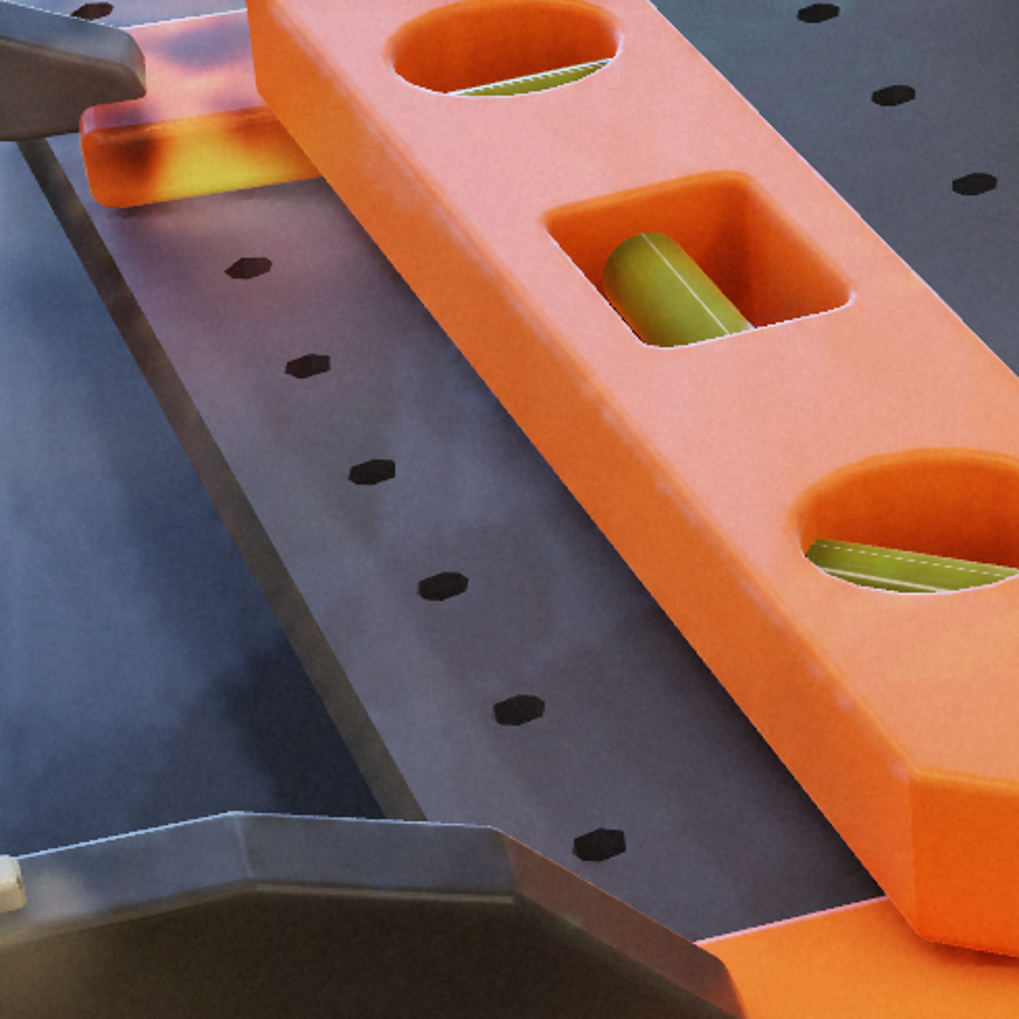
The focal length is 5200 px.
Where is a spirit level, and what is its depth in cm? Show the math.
Pixel: (762, 481)
Opposite edges: (619, 552), (941, 299)
Size in the image = sqrt((941 - 619)^2 + (552 - 299)^2) = 410 px
Physical size ≈ 3.9 cm
Distance from the camera = focal length * physical size / size in the image = 5200 * 3.9 / 410 = 49.5 cm
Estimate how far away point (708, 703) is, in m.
0.487
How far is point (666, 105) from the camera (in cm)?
53.5
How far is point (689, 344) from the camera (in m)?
0.502
